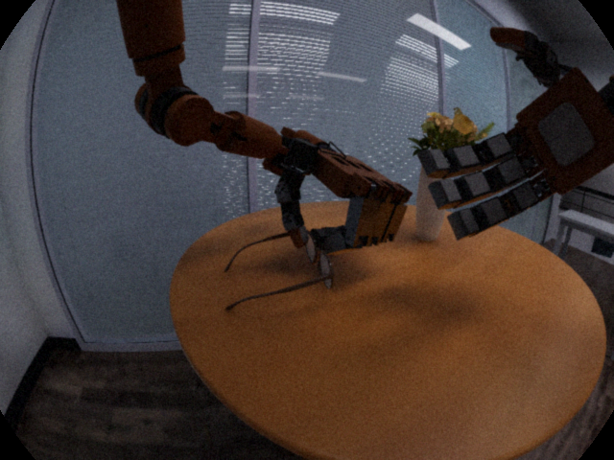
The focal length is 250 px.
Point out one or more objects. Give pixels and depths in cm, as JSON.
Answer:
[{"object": "glasses", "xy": [324, 264], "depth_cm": 34.1}, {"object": "flower bouquet", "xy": [462, 129], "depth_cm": 38.0}]

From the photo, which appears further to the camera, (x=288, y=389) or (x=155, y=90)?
(x=155, y=90)

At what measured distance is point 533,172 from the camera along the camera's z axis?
215mm

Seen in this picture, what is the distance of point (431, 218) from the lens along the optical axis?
0.539m

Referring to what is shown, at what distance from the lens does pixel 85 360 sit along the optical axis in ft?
2.663

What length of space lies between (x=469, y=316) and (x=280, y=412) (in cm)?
27.6

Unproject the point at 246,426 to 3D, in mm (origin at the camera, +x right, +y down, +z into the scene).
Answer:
(-234, 757, 709)

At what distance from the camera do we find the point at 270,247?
1.728 feet

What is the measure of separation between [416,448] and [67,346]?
171.0 cm

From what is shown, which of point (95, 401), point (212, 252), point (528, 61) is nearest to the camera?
point (528, 61)

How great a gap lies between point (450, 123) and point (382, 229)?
0.347m

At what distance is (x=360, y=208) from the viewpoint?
30.2 centimetres

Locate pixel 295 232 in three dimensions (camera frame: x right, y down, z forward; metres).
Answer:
(-0.018, 0.004, 0.377)

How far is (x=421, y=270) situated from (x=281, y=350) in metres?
0.303

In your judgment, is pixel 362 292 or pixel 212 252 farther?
pixel 212 252

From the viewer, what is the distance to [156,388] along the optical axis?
80.5 cm

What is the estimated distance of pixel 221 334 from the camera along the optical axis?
0.261 metres

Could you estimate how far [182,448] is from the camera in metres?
0.559
